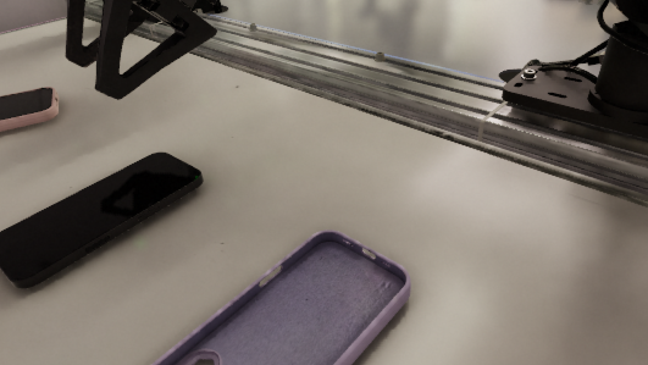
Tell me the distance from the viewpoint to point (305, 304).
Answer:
26.6 cm
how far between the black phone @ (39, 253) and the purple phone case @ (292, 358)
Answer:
19.8 cm
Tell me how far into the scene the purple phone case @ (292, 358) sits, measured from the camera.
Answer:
23.9 cm
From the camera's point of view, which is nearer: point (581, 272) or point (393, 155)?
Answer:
Point (581, 272)
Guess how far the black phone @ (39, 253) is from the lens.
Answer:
31.6 cm
